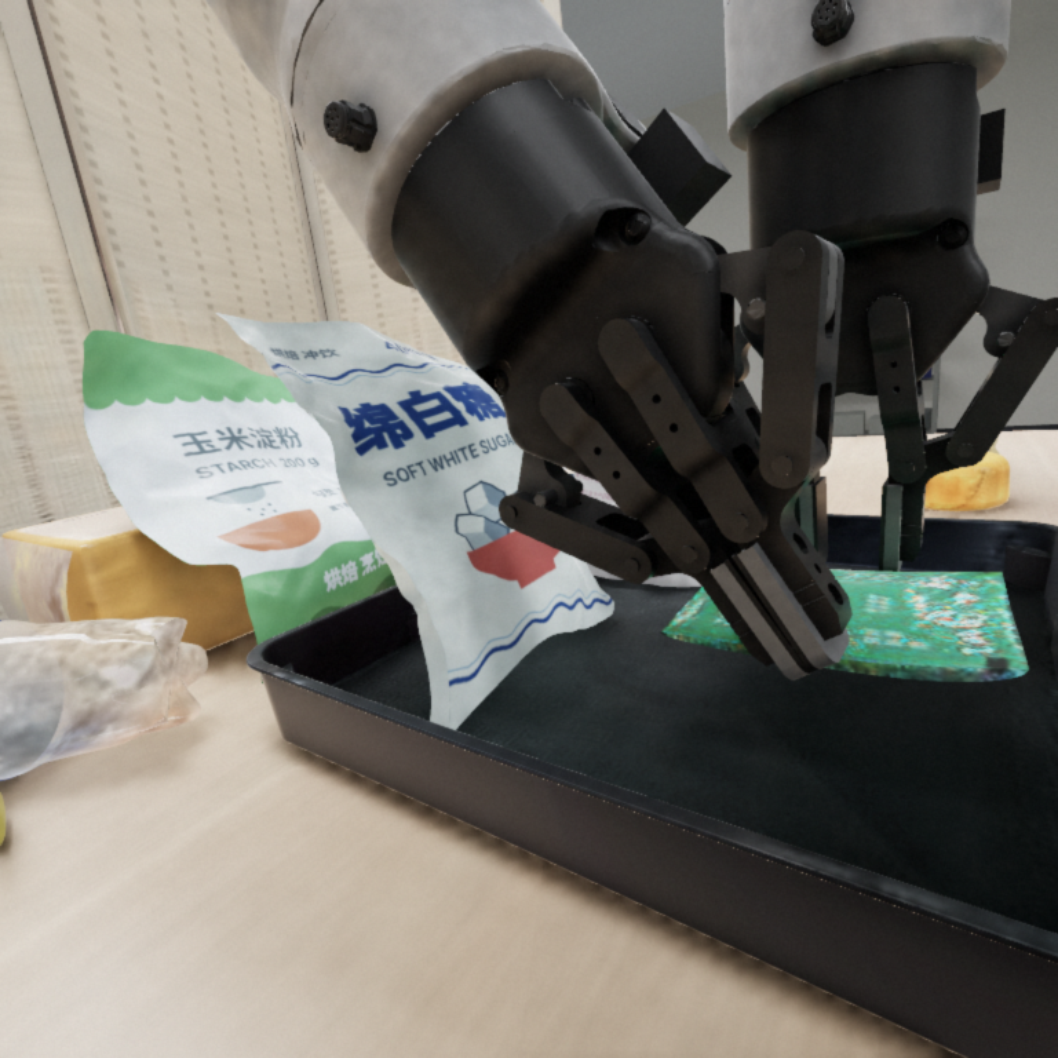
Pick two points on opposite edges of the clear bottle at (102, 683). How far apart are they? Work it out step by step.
Actual size ≈ 5.0 cm
Edges: (102, 620), (104, 749)
Apparent size = √((104 - 102)² + (749 - 620)²) = 129 px
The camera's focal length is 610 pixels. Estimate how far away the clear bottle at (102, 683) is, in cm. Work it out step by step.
Distance from the camera = focal length × actual size / apparent size = 610 × 5.0 / 129 = 23.6 cm
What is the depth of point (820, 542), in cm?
26.2
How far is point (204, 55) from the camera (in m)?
0.864
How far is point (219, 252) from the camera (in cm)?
86.2
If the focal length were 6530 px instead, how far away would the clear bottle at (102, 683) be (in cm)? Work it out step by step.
Distance from the camera = focal length × actual size / apparent size = 6530 × 5.0 / 129 = 253.1 cm
